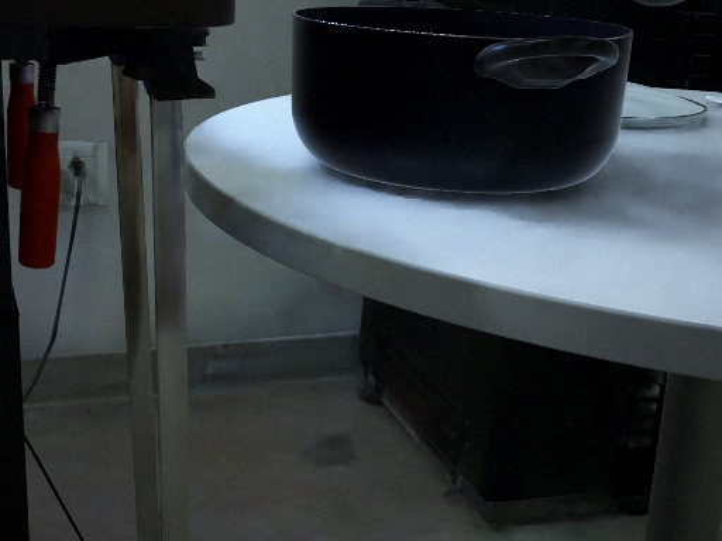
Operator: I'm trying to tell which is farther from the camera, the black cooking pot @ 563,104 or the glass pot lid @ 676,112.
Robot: the glass pot lid
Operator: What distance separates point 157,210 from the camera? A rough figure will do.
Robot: 0.66 m
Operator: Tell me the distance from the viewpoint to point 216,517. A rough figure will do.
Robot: 1.74 m
